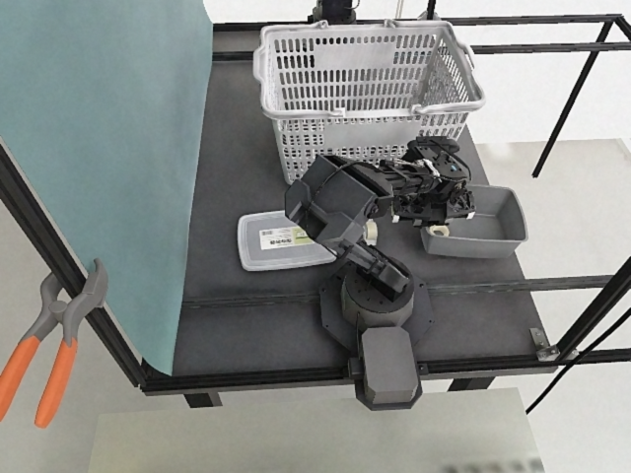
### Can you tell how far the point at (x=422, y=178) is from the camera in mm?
707

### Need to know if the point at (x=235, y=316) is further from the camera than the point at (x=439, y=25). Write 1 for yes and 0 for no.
0

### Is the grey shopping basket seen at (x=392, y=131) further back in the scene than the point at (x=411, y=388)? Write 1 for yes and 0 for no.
1

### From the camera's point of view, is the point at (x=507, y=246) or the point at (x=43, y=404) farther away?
point at (x=507, y=246)

